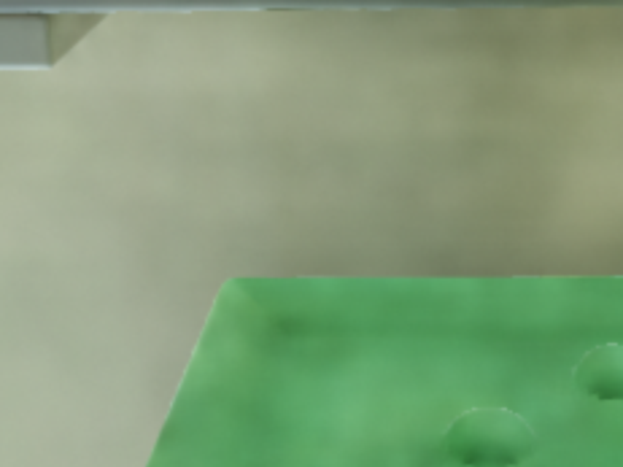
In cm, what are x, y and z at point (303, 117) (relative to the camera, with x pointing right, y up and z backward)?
(-0.1, 1.3, -17.5)

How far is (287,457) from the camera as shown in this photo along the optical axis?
127 millimetres

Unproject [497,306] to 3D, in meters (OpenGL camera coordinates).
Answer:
(0.018, -0.007, -0.146)

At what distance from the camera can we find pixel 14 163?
0.18m

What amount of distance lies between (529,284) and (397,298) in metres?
0.01

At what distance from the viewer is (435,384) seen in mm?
137

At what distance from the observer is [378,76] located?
0.565ft

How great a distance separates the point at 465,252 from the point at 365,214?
0.042 ft

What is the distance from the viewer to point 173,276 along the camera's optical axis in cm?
18.4

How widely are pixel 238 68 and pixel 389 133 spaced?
19 mm

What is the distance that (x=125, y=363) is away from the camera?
0.19 metres

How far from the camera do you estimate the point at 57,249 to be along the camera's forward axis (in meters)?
0.18

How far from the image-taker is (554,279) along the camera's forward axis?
0.484 feet

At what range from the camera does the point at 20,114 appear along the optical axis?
7.06 inches

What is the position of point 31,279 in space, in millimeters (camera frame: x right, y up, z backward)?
(-34, -6, -187)
